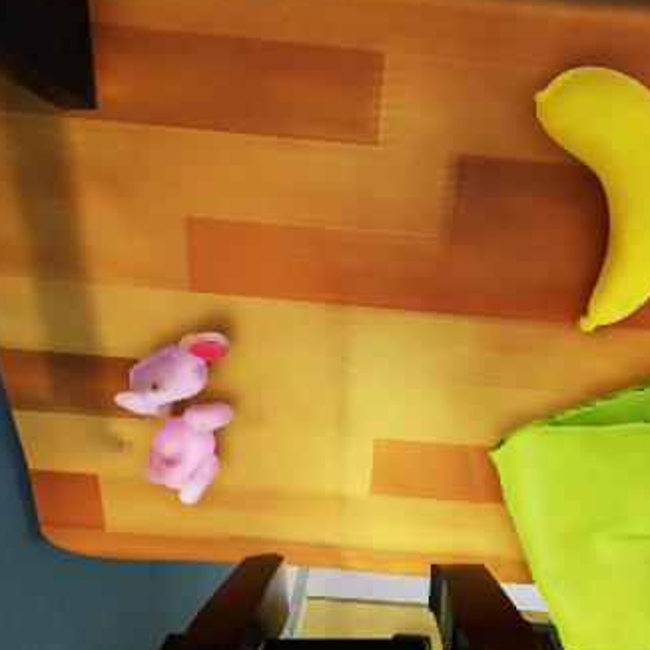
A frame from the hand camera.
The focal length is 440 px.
### How far back from the lens is the pink plush toy at [188, 449]? Measure in inches. Digits only.
7.3

### Out of the point at [294, 515] and the yellow banana at [637, 166], which one is the farther away?
point at [294, 515]

### Please estimate how far the pink plush toy at [188, 449] lies from the point at [381, 329]. Measure in inches. Digits only.
3.8

### What distance separates the point at [485, 617] from the camera? Measure in inches. Digits only.
3.8

### The point at [635, 48] is how far from the camera? Measure in inches. Digits only.
6.7

